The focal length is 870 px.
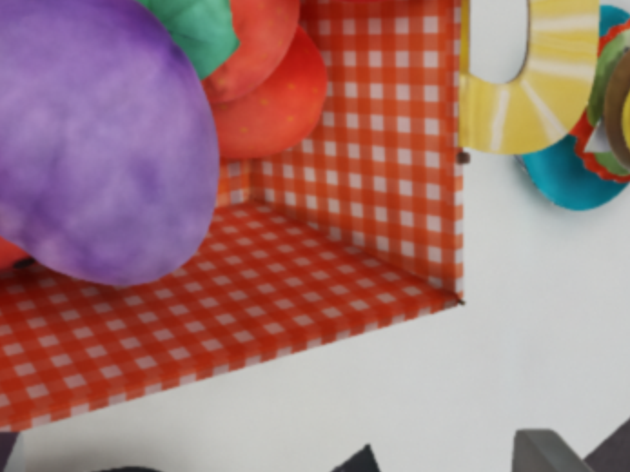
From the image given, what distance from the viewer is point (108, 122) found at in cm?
19.3

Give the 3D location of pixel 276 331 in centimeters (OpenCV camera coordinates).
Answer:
(-1.2, 2.8, 26.2)

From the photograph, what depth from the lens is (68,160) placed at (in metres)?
0.191

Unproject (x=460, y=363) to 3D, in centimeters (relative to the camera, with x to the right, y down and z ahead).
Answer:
(7.0, 6.3, 44.8)

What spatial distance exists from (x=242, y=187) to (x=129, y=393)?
0.422 ft

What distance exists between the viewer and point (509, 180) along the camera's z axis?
1.442 ft

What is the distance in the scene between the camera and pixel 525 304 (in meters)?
0.465

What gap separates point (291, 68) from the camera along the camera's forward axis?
0.280m

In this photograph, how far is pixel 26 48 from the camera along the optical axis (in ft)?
0.613

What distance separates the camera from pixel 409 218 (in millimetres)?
299

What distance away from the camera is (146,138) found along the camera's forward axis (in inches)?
7.80

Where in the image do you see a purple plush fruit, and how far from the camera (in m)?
(20, 113), 0.186 m

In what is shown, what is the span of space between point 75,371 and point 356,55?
140mm
